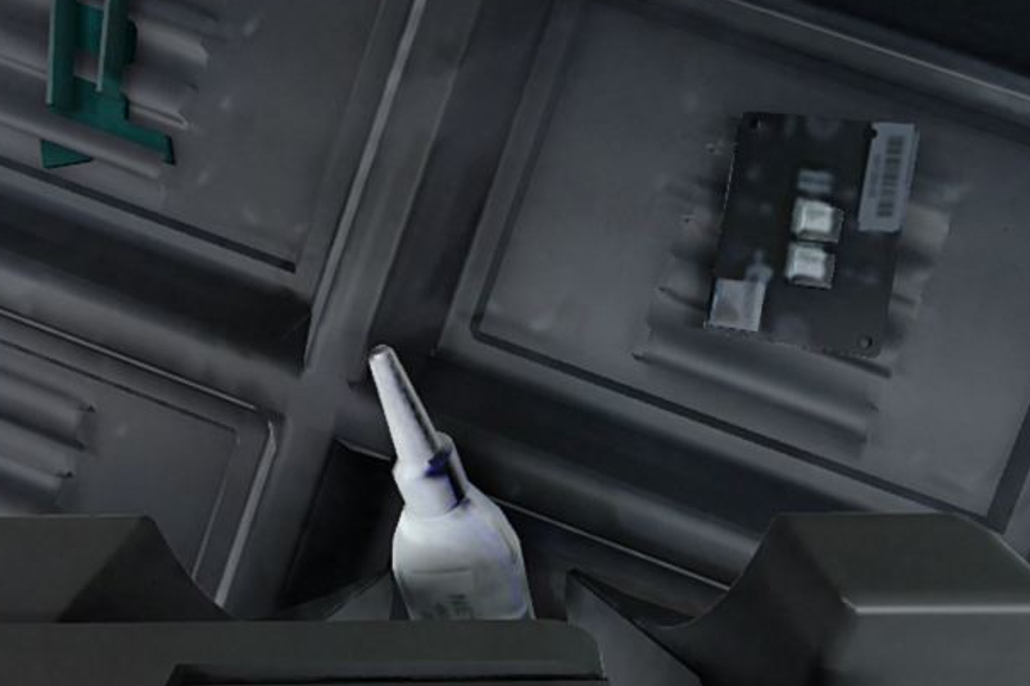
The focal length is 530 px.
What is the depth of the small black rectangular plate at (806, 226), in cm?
15.2
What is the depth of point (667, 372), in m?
0.166
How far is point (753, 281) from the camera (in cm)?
15.5
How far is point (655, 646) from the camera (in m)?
0.079
